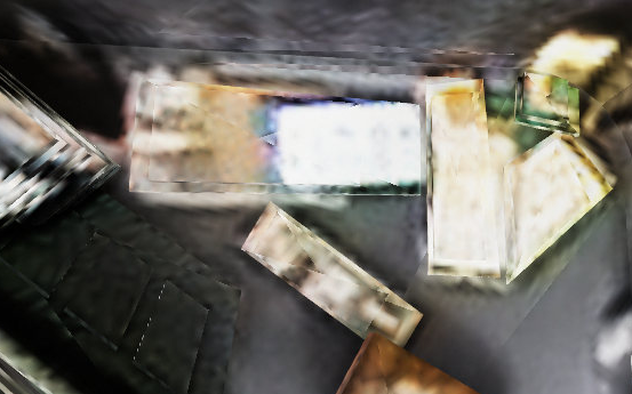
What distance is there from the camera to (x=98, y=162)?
0.102 meters

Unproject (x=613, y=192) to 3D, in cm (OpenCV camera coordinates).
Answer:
(7.8, -0.1, 10.6)

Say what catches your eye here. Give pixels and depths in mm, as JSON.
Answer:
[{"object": "long rectangular block", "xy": [193, 121], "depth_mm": 116}]

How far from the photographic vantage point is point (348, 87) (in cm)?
11.8

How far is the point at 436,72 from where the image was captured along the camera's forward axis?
0.116 m

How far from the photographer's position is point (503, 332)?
103 millimetres

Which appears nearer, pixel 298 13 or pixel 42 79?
pixel 298 13

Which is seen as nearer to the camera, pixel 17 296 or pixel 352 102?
pixel 17 296

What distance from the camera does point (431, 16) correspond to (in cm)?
9.7

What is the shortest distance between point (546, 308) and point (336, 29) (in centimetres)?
8.4

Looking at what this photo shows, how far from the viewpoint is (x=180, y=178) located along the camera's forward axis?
0.114 m

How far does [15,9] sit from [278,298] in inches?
3.20

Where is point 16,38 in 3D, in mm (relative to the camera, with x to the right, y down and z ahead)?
(-65, -35, 123)

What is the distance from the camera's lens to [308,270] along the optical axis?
10.7cm

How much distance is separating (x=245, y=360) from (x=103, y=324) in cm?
3.1

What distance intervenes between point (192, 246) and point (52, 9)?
5.6 cm

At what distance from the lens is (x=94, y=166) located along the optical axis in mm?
102
